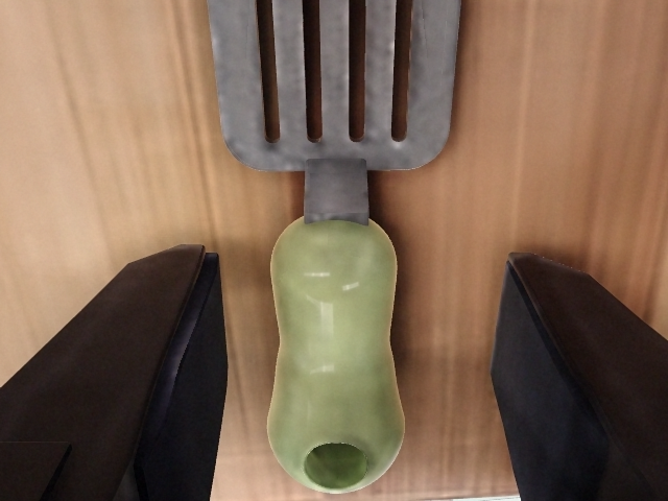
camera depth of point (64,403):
62 millimetres.
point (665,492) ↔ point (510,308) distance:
39 millimetres.
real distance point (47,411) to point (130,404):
8 millimetres.
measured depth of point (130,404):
62 millimetres.
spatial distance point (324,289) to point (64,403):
35 millimetres.
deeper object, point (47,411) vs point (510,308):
Point (510,308).
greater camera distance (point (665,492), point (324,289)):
Point (324,289).
